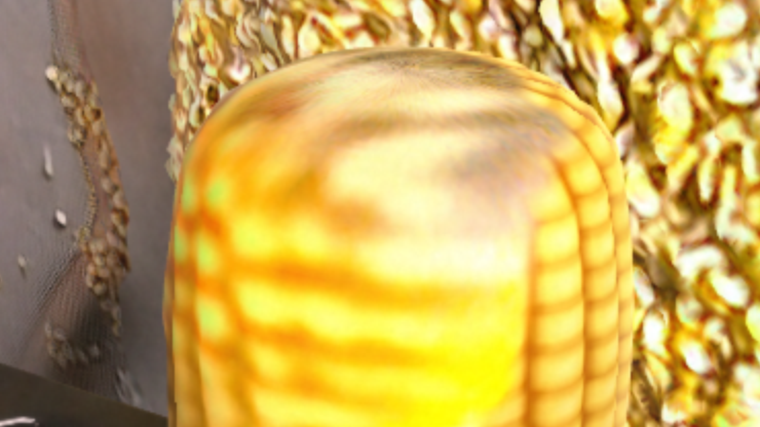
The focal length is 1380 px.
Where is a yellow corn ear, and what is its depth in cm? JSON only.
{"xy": [362, 226], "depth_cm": 13.9}
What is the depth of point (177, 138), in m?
0.54
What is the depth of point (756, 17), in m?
0.30
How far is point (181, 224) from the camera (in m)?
0.15
